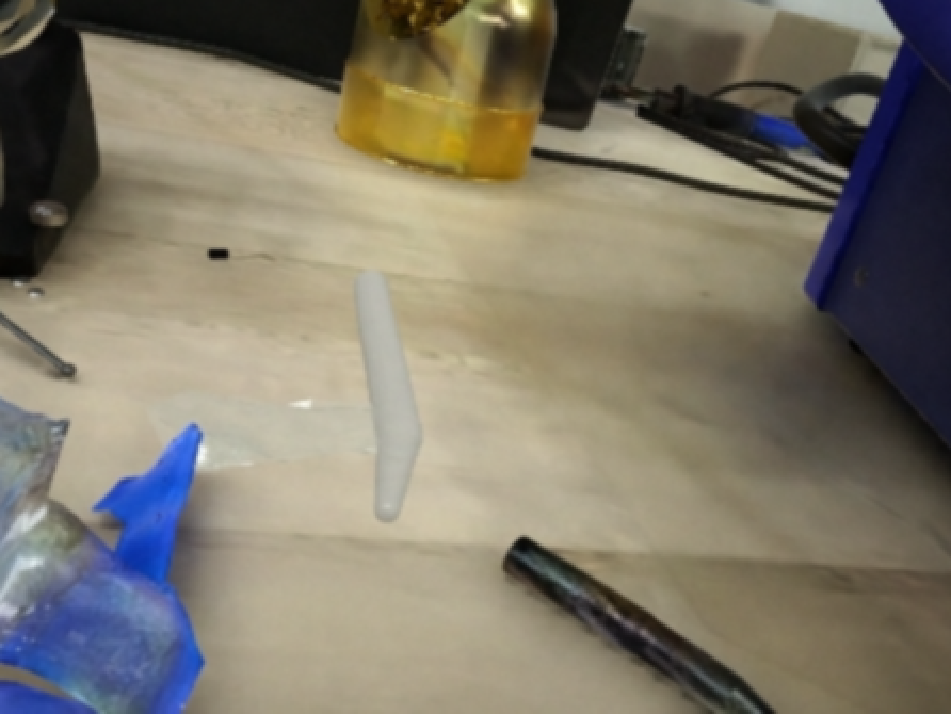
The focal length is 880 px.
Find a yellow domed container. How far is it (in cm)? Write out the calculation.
Location: (425, 84)
Edge pixels: (352, 38), (547, 74)
Span in the image = √((547 - 352)² + (74 - 38)²) = 198 px
True span ≈ 6.4 cm
Depth = focal length · true span / span in the image = 880 · 6.4 / 198 = 28.4 cm
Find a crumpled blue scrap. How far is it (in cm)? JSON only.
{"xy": [45, 589], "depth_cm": 7.4}
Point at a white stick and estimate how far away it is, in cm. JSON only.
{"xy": [374, 333], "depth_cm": 15.1}
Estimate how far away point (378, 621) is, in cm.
10.0
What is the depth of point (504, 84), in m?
0.272
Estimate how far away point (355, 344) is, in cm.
16.1
